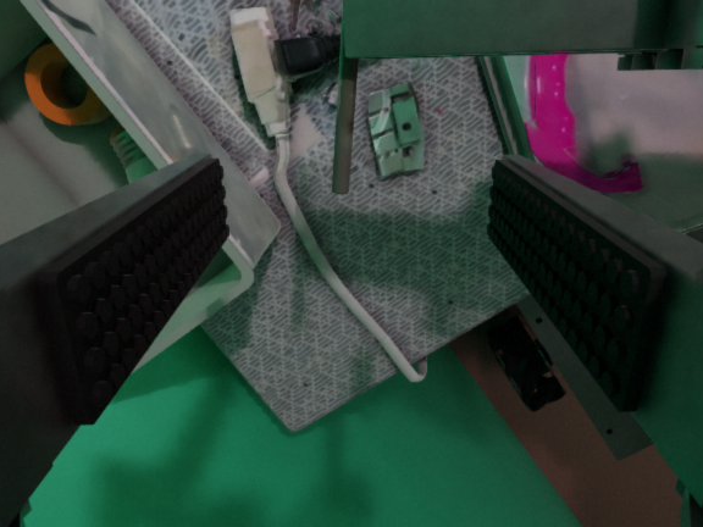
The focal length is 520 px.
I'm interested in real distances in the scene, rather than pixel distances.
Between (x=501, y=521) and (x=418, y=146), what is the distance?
621 mm

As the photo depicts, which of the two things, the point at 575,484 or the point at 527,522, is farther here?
the point at 575,484

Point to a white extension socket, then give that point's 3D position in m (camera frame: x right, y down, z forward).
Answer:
(260,87), at (-0.046, -0.090, 0.270)

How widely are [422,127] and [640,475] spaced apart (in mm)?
1242

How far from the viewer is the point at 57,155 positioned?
0.308m

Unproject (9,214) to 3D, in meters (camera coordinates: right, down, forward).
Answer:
(-0.169, -0.025, 0.272)

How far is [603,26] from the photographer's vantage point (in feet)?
0.398

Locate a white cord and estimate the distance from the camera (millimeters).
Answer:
(319, 261), 310 millimeters

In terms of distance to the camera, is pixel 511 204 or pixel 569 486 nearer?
pixel 511 204

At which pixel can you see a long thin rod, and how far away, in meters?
(343, 188), 0.161 meters

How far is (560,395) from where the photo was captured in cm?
97.1

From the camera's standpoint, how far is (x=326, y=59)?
26.1 cm

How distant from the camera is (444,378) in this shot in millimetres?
918

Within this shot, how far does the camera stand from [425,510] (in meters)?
0.520

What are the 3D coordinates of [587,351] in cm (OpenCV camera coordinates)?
(3.4, 1.3, 7.2)

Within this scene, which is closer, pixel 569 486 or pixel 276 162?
pixel 276 162

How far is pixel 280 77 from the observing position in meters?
0.269

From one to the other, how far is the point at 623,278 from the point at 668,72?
244 mm

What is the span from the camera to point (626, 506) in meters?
1.211

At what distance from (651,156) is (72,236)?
0.904 feet
